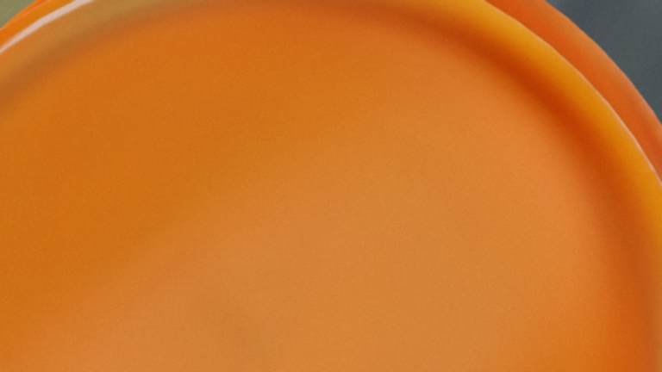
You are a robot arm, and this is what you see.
camera depth of the spot at (140, 131) (centimetres) ... 7
3D dist the spot at (431, 15) to the spot at (190, 350) (centimetres) ... 3
the spot at (118, 359) camera depth (centimetres) ... 6
true distance the spot at (332, 34) to the spot at (231, 114) (centimetres) ... 1
the spot at (190, 350) depth (centimetres) ... 6
